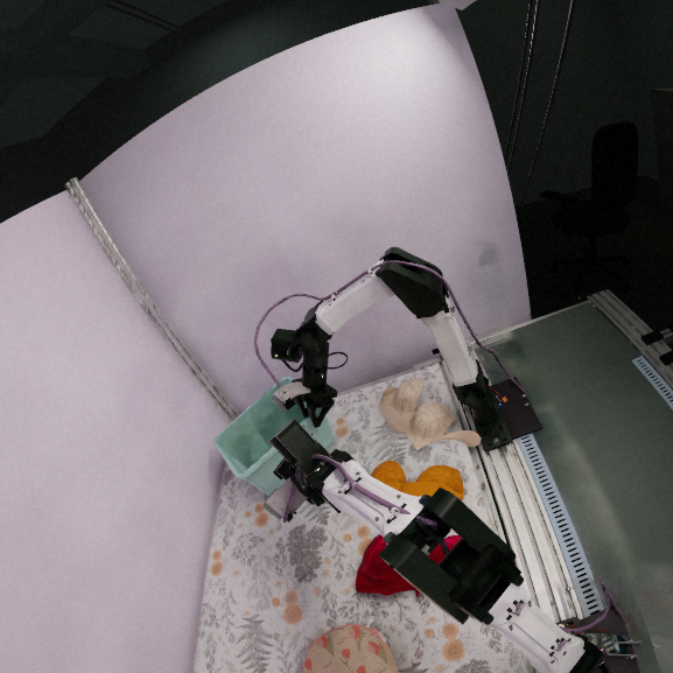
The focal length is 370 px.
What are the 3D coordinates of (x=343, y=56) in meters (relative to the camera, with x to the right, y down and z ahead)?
(0.004, -0.629, 0.673)

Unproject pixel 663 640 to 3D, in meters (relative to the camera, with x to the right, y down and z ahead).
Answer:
(0.520, 0.479, 0.276)

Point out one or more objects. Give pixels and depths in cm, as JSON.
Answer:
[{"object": "beige bra", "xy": [425, 429], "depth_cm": 85.6}]

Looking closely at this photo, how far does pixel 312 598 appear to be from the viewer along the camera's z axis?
637mm

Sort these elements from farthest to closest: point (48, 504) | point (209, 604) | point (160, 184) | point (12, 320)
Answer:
1. point (160, 184)
2. point (209, 604)
3. point (12, 320)
4. point (48, 504)

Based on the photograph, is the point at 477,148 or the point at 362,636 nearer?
the point at 362,636

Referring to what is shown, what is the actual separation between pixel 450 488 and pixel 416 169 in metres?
0.729

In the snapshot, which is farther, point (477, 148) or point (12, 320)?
point (477, 148)

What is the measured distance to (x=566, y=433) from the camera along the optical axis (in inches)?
27.28

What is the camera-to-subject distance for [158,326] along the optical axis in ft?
3.326

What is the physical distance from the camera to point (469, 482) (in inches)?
28.26

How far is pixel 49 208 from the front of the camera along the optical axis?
706 mm

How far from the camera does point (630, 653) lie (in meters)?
0.294

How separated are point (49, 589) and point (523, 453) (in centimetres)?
98.5

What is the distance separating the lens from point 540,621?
27.7cm

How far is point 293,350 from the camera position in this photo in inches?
32.08

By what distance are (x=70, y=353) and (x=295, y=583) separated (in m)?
0.709

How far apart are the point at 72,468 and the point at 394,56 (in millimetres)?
1104
